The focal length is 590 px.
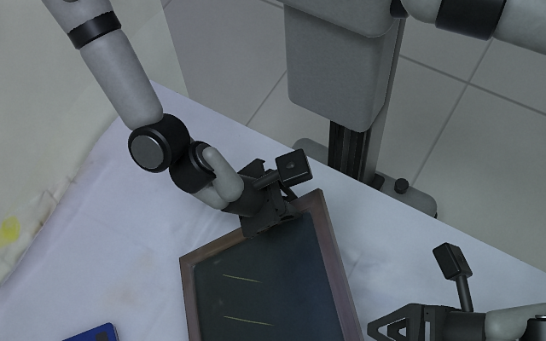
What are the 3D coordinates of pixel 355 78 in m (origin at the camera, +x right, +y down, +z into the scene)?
(0.131, -0.147, 0.934)

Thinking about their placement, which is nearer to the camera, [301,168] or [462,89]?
[301,168]

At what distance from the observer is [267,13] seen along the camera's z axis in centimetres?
232.7

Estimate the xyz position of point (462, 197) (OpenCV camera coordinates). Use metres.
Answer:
(0.612, 0.087, 1.891)

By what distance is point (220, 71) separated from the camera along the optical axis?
7.207 ft

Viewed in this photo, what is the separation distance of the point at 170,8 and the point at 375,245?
1654 millimetres

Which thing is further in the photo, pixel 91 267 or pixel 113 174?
pixel 113 174

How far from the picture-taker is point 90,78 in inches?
43.03

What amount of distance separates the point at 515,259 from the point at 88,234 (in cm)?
76.6

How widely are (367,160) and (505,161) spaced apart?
77.2 cm

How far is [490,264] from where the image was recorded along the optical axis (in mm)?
1018

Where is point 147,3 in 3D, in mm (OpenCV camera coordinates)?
(-245, -324, 1142)

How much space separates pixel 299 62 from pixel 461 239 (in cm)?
42.6

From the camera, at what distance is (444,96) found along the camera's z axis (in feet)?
6.85

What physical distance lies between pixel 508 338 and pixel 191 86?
168.9 centimetres

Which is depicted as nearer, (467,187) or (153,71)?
(153,71)

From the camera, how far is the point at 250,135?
3.838 feet

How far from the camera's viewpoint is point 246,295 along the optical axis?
3.039 feet

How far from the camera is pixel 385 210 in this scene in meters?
1.08

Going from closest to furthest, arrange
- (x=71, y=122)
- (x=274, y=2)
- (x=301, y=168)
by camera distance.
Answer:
(x=301, y=168), (x=71, y=122), (x=274, y=2)

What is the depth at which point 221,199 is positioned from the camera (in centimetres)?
80.3

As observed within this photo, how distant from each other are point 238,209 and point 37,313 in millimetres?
455

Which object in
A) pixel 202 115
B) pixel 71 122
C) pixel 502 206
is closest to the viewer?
pixel 71 122
